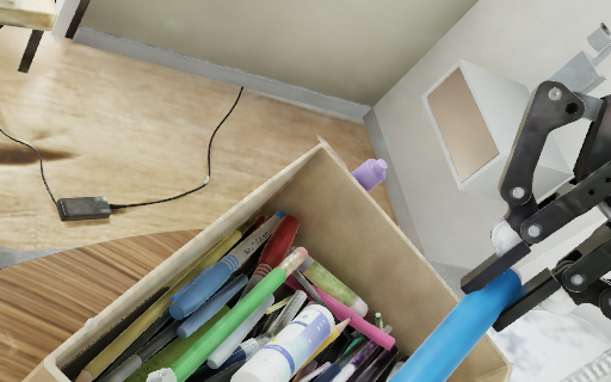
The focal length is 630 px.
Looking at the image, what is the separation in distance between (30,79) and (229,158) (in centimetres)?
58.1

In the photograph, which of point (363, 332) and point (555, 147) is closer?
point (363, 332)

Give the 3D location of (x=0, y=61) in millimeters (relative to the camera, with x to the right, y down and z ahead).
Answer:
(-778, -330, 1603)

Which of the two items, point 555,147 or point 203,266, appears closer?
point 203,266

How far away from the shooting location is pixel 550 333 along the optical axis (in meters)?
1.259

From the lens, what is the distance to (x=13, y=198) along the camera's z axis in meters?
1.413

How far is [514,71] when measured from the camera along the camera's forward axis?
1.880m

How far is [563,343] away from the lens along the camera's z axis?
1254mm

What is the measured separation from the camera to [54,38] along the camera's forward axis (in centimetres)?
175.0

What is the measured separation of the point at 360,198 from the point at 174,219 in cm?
127.7

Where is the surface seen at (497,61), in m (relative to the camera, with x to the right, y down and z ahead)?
(0.592, -0.400, 1.941)

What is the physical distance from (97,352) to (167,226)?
4.355 feet

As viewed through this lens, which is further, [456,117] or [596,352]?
[456,117]

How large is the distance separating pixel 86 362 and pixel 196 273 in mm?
89

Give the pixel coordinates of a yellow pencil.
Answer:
[88, 373]

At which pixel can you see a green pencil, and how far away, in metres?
[291,260], 0.405 metres

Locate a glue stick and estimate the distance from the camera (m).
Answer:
[303,345], 0.369 m

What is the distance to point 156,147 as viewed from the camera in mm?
1742

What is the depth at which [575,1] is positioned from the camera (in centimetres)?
174.7

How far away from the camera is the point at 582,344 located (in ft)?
4.218
